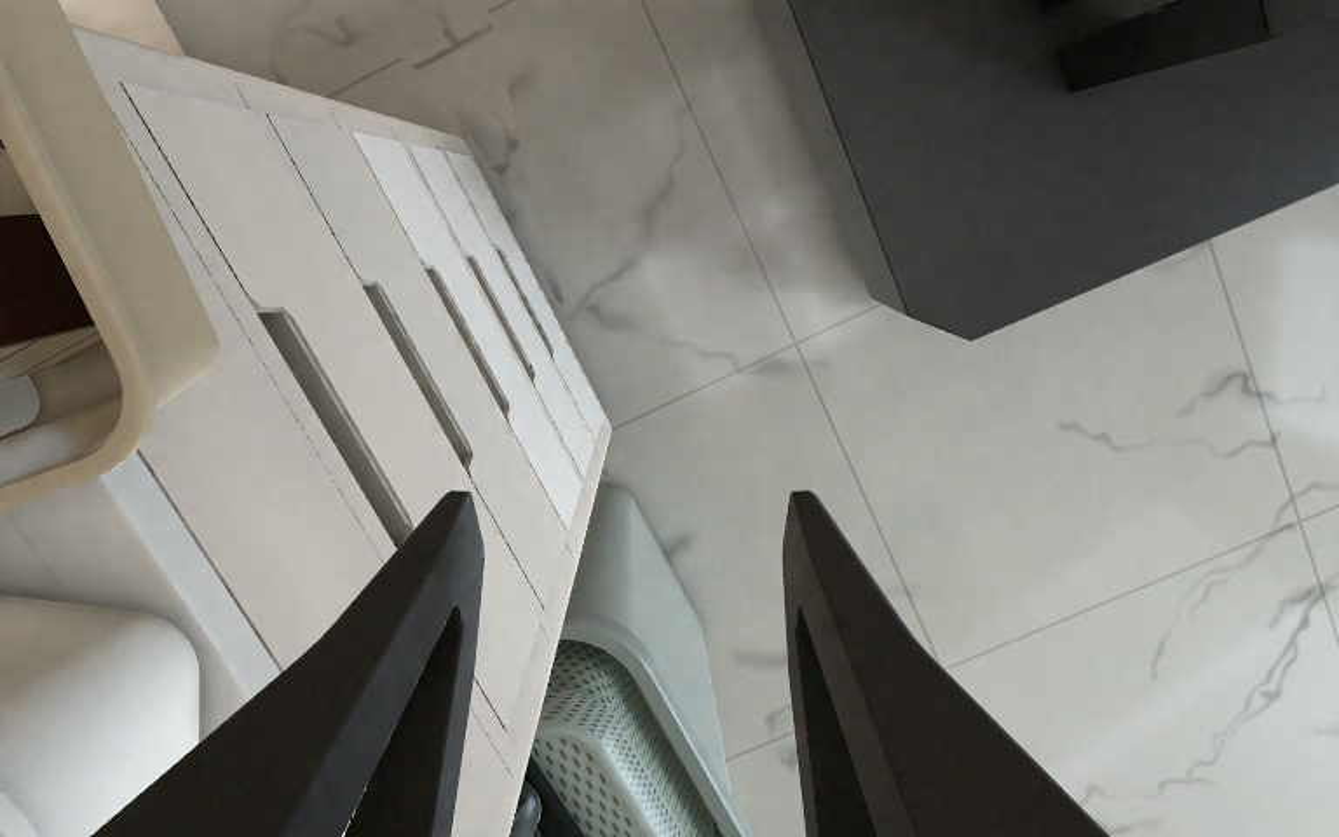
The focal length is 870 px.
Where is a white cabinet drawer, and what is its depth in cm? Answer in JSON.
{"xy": [393, 161], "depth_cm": 85.3}
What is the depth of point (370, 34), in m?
1.230
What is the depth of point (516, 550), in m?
0.700
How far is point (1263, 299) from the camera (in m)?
1.319
